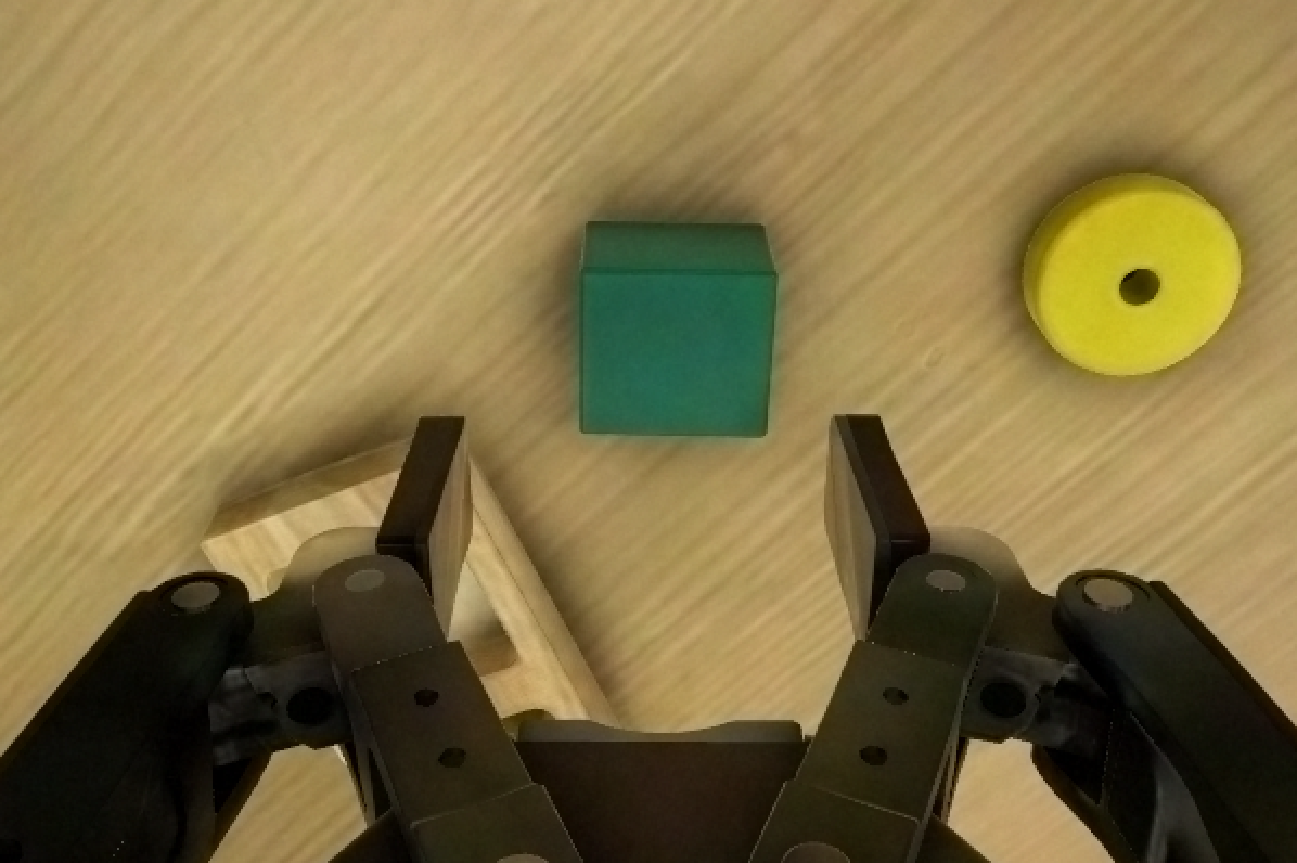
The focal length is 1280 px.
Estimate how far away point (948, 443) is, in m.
0.256
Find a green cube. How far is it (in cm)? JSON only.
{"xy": [682, 287], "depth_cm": 21.5}
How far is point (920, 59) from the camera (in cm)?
22.4
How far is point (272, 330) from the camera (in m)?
0.246
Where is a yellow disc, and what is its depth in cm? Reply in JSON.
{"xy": [1089, 233], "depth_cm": 22.6}
